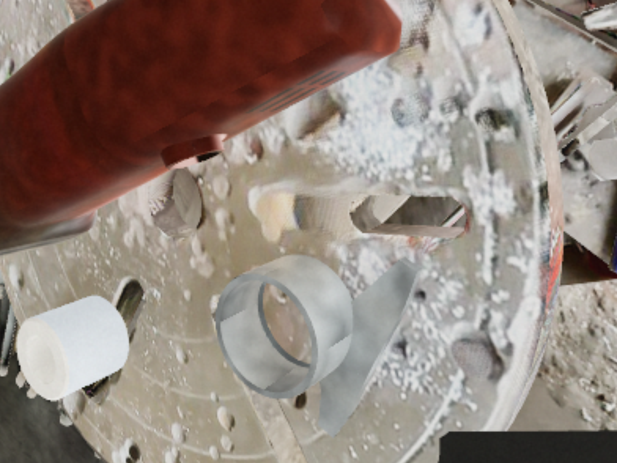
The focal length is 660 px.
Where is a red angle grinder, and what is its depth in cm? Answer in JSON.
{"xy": [332, 21], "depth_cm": 15.3}
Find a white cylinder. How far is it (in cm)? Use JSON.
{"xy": [88, 344], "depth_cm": 26.3}
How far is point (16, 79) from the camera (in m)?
0.211
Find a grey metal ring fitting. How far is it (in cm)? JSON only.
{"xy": [332, 322], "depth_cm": 19.4}
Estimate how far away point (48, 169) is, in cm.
20.8
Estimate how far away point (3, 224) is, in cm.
23.4
